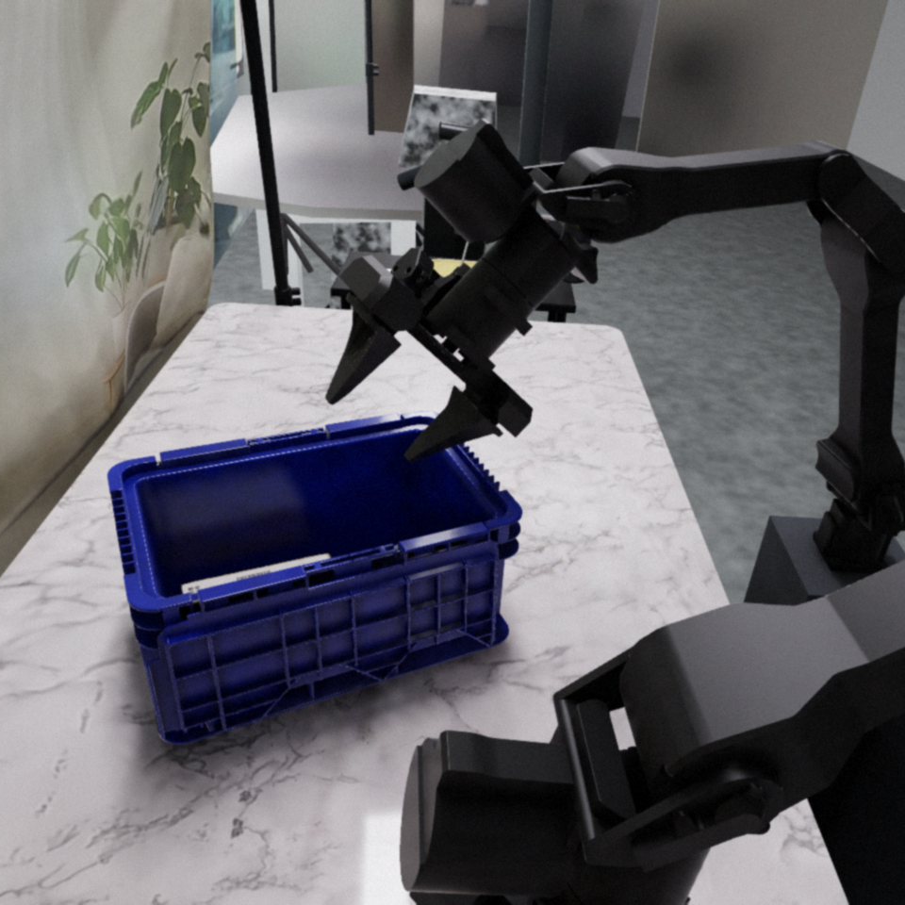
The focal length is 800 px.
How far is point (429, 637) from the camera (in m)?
0.637
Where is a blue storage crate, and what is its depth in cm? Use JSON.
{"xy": [347, 501], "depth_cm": 77.2}
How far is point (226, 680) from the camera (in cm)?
57.1
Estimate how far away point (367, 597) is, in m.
0.598
